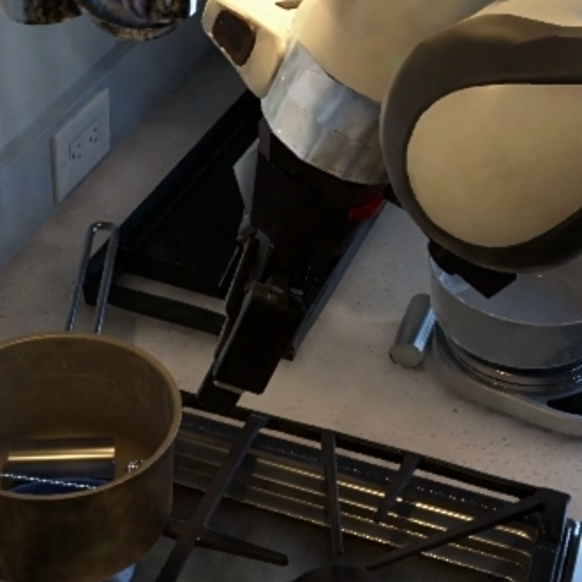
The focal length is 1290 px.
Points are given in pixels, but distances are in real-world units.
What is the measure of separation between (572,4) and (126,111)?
1034 mm

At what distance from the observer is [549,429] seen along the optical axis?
1.130 meters

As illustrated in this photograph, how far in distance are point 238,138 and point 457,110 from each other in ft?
3.353

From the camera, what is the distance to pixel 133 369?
96.0cm

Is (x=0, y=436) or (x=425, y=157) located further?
(x=0, y=436)

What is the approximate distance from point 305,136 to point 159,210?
0.740 metres

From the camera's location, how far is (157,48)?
5.000 ft

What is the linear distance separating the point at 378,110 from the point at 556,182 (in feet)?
0.470

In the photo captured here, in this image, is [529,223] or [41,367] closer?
[529,223]

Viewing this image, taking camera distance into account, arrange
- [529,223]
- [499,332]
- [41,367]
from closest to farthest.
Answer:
[529,223], [41,367], [499,332]

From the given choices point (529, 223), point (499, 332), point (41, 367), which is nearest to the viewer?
point (529, 223)

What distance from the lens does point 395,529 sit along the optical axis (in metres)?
1.052

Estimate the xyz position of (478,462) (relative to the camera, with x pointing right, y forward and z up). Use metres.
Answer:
(0.159, 1.092, -0.146)

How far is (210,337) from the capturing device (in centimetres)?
120.9

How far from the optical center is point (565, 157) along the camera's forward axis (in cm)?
45.4

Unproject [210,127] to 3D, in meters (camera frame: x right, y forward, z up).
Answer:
(-0.095, 1.527, 0.193)

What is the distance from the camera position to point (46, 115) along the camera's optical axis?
1322 mm

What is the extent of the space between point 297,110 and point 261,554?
0.435 meters

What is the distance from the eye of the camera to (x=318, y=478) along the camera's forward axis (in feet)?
3.502

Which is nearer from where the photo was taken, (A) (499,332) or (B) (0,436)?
(B) (0,436)

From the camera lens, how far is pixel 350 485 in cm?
106.2

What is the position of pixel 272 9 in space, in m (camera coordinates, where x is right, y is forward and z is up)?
(-0.009, 0.636, 0.139)

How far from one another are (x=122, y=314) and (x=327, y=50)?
68.7cm
